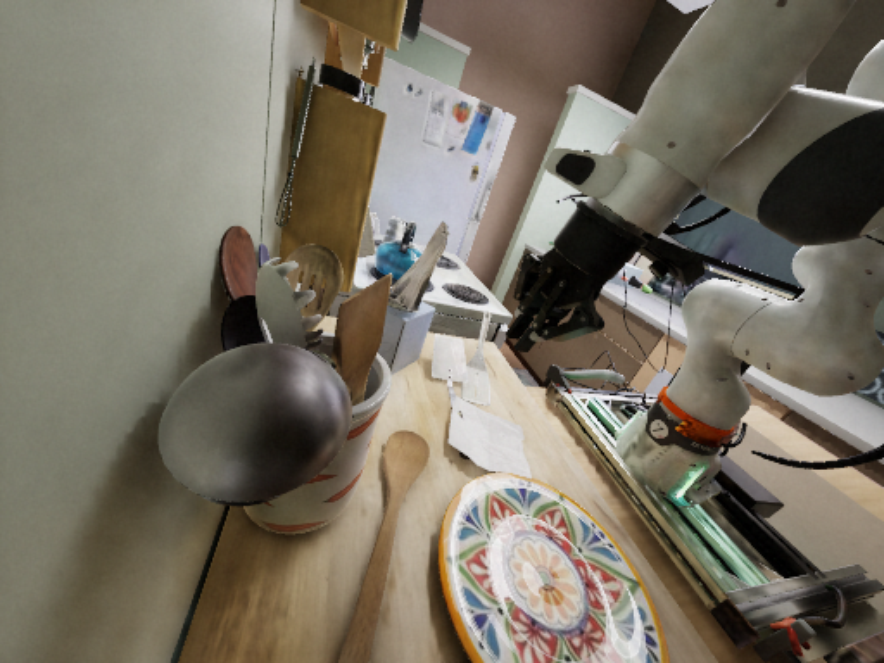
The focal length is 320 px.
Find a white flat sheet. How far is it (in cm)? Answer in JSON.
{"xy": [494, 437], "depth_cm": 56.8}
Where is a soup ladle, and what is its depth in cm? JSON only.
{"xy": [256, 422], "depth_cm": 13.4}
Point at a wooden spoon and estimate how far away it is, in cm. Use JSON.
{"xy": [399, 448], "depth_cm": 47.8}
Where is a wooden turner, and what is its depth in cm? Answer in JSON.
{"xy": [354, 344], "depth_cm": 23.1}
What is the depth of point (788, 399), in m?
1.24
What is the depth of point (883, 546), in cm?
70.9
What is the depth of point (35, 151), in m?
0.07
